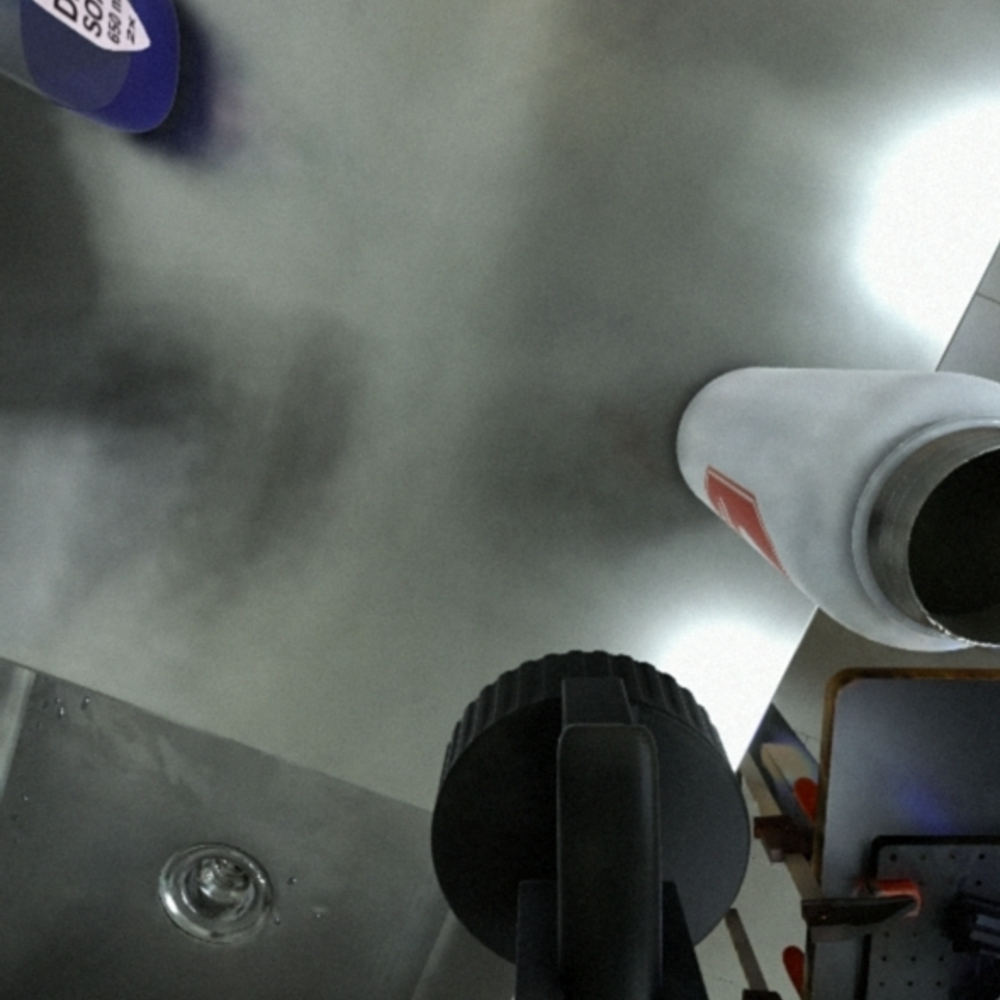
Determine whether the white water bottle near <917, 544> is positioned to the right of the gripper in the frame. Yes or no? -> Yes.
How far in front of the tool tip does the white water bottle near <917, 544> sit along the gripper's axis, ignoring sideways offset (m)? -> 0.161 m.
